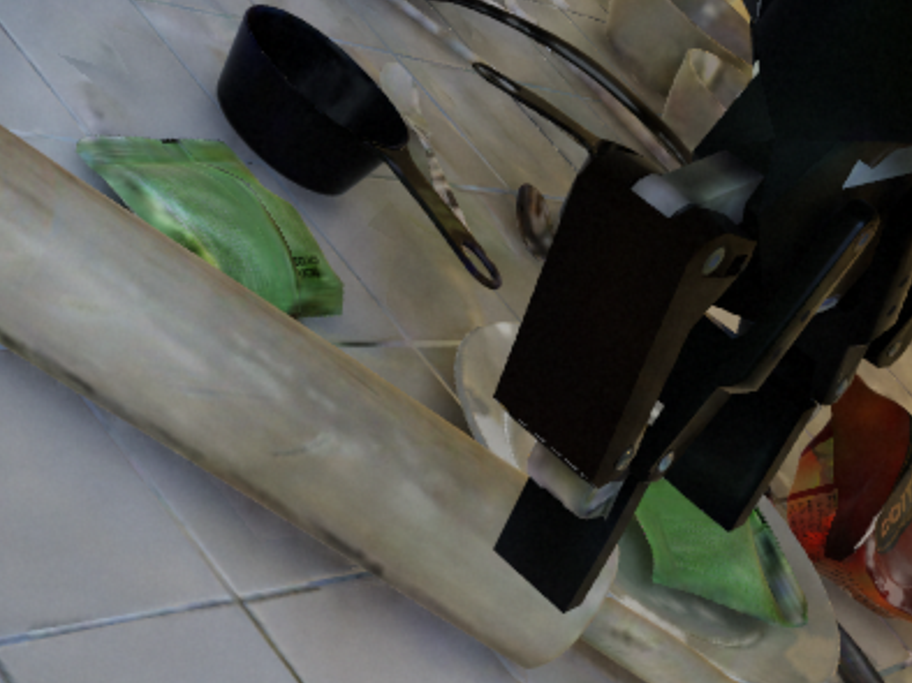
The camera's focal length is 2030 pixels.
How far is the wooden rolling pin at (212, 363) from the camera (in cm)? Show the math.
Actual size ~ 5.8 cm
Opposite edges: (162, 444), (256, 294)
Apparent size = sqrt((256 - 162)**2 + (444 - 294)**2) = 177 px
Depth = focal length * actual size / apparent size = 2030 * 5.8 / 177 = 66.5 cm
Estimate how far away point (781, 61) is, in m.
0.358
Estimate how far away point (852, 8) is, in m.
0.349
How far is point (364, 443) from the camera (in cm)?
66.7
